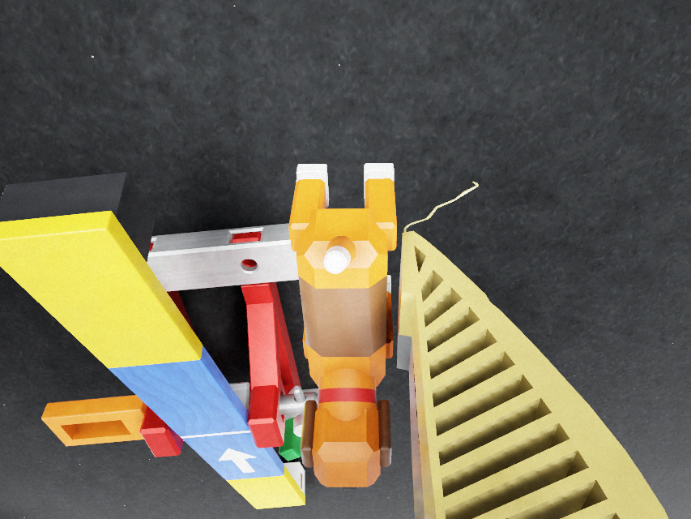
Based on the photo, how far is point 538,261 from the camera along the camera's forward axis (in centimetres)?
21.1

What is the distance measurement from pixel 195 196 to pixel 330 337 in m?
0.122

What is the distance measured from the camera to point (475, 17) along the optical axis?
6.05 inches

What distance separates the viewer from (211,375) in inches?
6.48

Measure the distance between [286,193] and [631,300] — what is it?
143 millimetres

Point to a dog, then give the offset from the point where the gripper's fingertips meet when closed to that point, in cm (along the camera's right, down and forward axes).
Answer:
(340, 298), offset (-1.0, 0.1, -1.2)

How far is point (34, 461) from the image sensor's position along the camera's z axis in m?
0.294

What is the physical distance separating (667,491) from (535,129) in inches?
10.53

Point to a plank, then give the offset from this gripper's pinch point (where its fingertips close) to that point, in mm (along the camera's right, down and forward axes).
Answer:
[138, 327], offset (-60, 12, 51)

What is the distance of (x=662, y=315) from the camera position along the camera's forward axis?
23.2 cm

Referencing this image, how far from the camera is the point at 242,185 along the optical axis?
188 millimetres

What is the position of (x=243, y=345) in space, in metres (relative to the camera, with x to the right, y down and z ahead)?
(-0.042, 0.035, 0.239)

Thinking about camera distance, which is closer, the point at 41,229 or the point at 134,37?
the point at 41,229

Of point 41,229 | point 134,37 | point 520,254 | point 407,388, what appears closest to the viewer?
point 41,229

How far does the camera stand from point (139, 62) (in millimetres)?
161

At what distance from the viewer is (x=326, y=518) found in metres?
0.342

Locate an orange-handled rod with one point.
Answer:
[112, 426]

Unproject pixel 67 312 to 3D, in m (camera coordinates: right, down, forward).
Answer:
(-0.063, 0.012, 0.133)

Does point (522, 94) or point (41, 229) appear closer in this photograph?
point (41, 229)

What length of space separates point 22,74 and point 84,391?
147 millimetres
